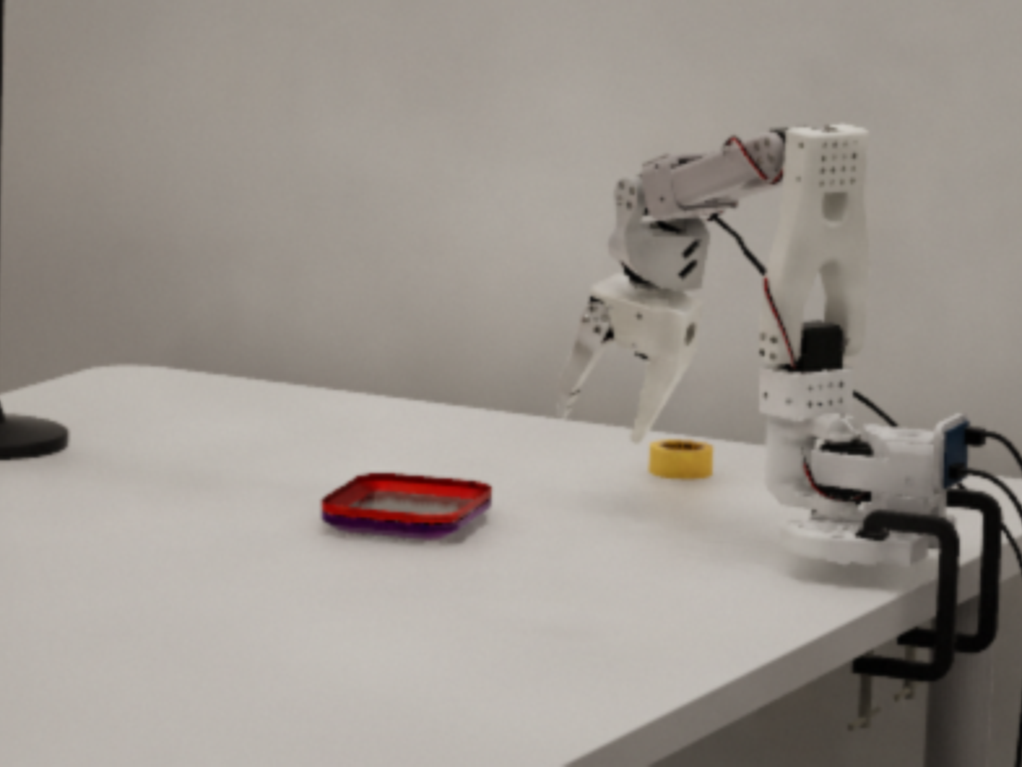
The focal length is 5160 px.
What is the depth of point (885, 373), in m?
3.47
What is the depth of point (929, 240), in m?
3.44
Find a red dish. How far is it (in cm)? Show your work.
Pixel: (365, 492)
Edges: (330, 492), (478, 505)
Span in pixels = sqrt((478 - 330)^2 + (505 - 492)^2) = 149 px
Physical span ≈ 9.4 cm
Distance from the camera = focal length * physical span / span in pixels = 5160 * 9.4 / 149 = 325.5 cm
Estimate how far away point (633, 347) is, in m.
3.23
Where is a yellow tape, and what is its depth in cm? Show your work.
Pixel: (698, 461)
Edges: (647, 458), (712, 458)
Span in pixels = 712 - 647 = 65 px
Physical span ≈ 4.2 cm
Distance from the camera = focal length * physical span / span in pixels = 5160 * 4.2 / 65 = 333.4 cm
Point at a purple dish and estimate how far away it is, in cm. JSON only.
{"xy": [365, 523], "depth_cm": 313.7}
